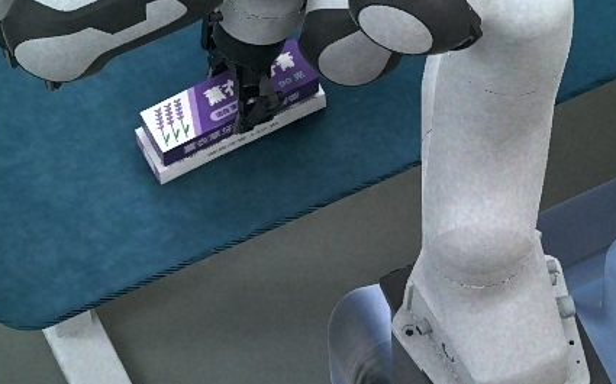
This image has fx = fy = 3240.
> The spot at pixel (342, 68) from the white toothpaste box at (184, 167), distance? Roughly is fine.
Approx. 0.3 meters.
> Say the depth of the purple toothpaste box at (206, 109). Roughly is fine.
Approx. 3.4 meters.
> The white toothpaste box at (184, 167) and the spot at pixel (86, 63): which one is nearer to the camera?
The spot at pixel (86, 63).
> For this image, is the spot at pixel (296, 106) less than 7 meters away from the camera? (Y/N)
Y.
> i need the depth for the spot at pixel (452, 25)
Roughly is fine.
Approx. 2.7 meters.
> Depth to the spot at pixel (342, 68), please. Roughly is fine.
Approx. 3.1 meters.
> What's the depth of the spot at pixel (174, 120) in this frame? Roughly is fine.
Approx. 3.4 meters.
